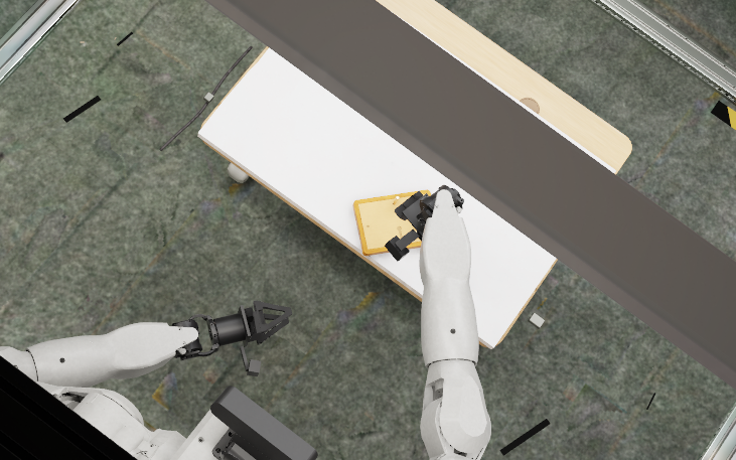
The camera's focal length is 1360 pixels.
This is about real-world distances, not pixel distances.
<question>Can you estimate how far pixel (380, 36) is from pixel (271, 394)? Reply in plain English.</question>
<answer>Straight line: 7.5 ft.</answer>
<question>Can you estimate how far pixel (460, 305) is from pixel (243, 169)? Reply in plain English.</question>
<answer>Straight line: 2.2 ft.</answer>
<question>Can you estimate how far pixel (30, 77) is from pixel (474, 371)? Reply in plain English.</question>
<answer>Straight line: 5.8 ft.</answer>
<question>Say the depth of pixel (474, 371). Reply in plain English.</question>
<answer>8.1 ft from the camera.</answer>
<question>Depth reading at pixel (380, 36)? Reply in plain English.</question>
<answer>About 4.4 ft.</answer>
